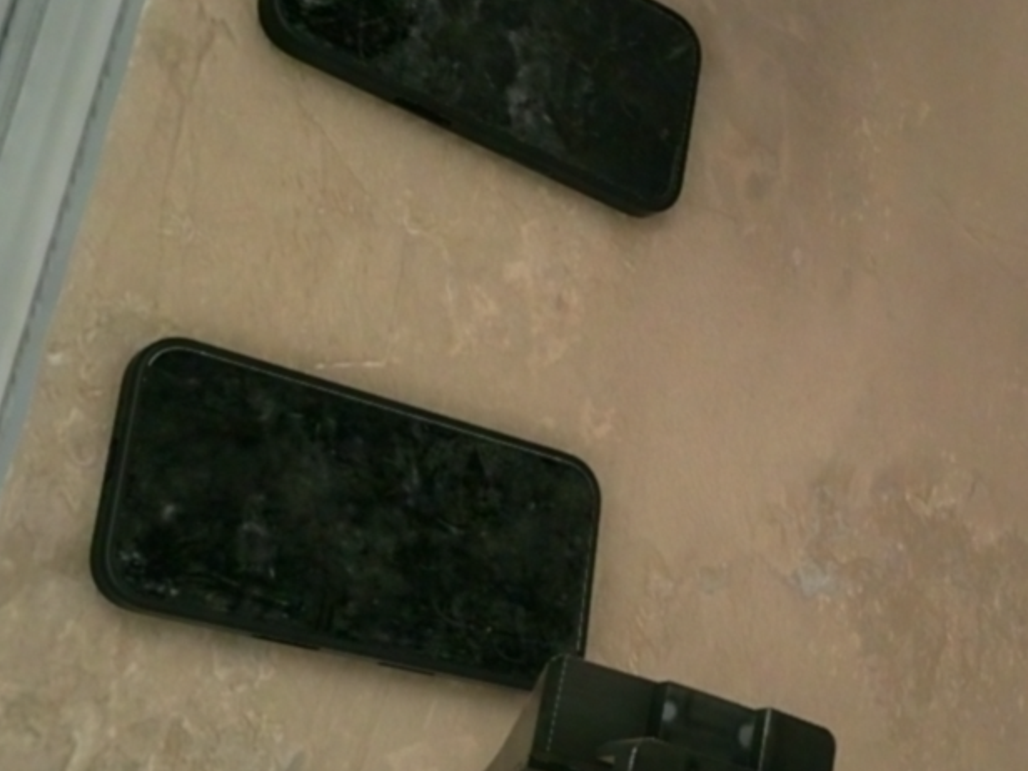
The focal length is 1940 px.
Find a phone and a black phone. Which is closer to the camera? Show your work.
Phone: pixel (287, 538), depth ≈ 53.9 cm
Black phone: pixel (504, 14), depth ≈ 61.8 cm
Comparison: 53.9 < 61.8
Closer to the camera: phone
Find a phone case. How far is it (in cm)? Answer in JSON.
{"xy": [474, 134], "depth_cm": 60.6}
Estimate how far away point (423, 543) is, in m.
0.566
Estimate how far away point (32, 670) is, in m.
0.500
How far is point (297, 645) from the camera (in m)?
0.542
